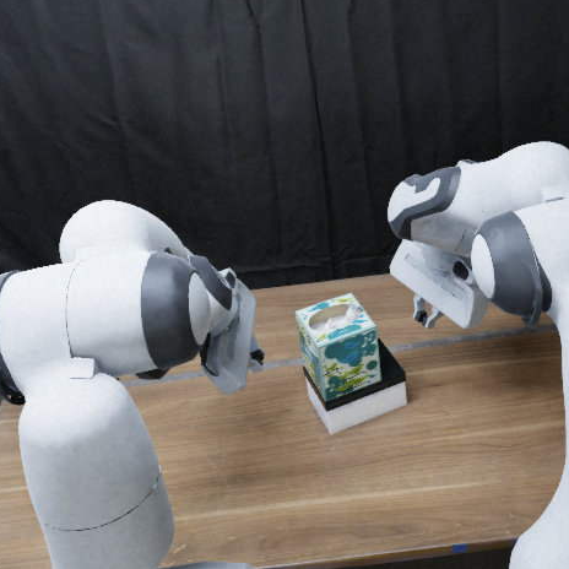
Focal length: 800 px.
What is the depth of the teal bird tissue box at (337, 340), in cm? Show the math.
True size ≈ 16.7 cm
Opposite edges: (323, 301), (355, 389)
Size in the image = √((355 - 323)² + (389 - 301)²) = 94 px
Depth = focal length · true size / size in the image = 800 · 16.7 / 94 = 142.1 cm
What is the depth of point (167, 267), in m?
0.72
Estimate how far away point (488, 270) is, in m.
0.80
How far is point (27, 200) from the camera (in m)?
1.70
